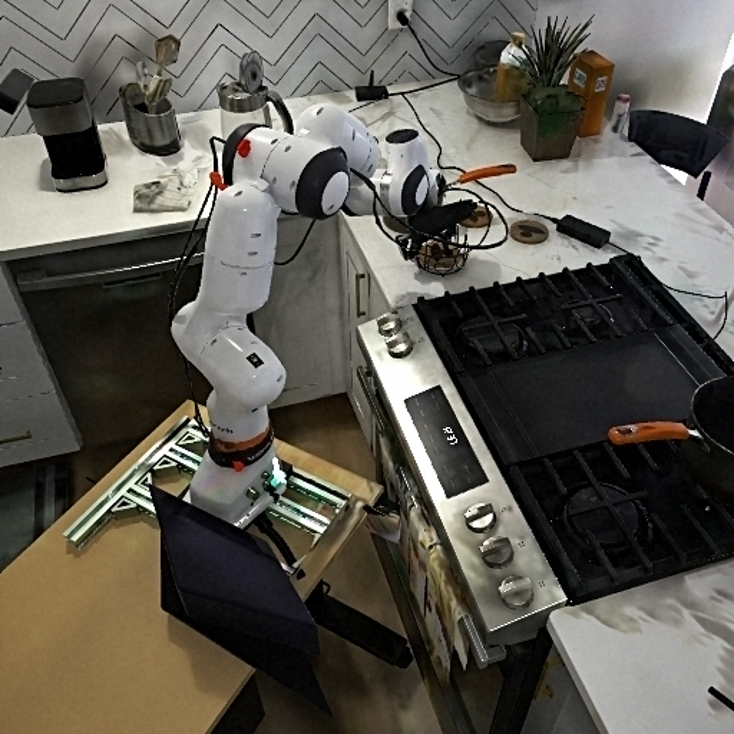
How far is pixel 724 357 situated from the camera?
59.11 inches

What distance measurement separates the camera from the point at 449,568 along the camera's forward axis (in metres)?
1.348

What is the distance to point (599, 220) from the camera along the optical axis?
191.5 cm

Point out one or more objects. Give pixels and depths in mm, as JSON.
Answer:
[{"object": "brown coaster", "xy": [522, 232], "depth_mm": 1859}, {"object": "green plant", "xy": [542, 116], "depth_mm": 2017}, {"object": "black power adapter", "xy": [581, 234], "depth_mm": 1830}, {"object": "black stove grate", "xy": [518, 476], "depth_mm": 1290}, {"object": "bar stool", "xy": [688, 141], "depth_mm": 2182}]

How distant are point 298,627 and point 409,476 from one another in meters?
0.416

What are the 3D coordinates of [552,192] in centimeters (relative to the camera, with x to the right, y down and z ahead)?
(50.7, -47.5, 201.3)

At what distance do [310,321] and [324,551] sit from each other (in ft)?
3.314

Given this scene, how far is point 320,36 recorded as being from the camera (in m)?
2.346

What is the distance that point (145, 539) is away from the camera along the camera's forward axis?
4.824 feet

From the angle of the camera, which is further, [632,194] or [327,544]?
[632,194]

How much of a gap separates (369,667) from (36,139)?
184.6 cm

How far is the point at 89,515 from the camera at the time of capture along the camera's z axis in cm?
148.4

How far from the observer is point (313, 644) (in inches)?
47.96

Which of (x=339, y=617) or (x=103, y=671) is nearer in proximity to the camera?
(x=103, y=671)

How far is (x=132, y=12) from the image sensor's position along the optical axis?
2149 mm

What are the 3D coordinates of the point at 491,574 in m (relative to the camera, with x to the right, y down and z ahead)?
(0.202, 0.337, 1.200)

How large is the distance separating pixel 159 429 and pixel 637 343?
1065mm
